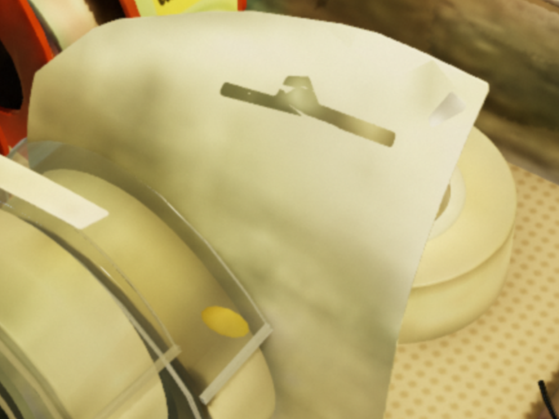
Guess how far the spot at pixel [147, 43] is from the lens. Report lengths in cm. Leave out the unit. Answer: 26.6
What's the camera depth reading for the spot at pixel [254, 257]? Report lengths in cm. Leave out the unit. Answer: 27.0
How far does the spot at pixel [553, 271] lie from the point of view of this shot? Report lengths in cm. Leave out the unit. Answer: 34.5
